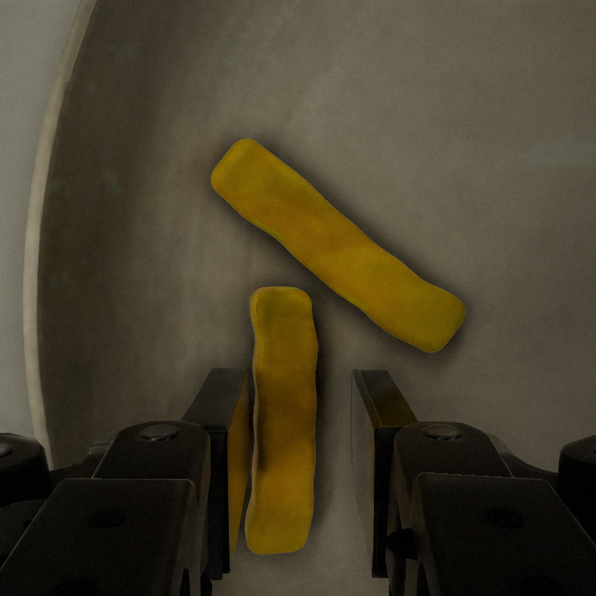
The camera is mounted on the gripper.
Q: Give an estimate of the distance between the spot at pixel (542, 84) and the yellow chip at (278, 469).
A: Approx. 91 mm.
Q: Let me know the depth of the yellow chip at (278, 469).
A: Approx. 120 mm.
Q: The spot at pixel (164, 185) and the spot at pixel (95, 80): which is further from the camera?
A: The spot at pixel (164, 185).
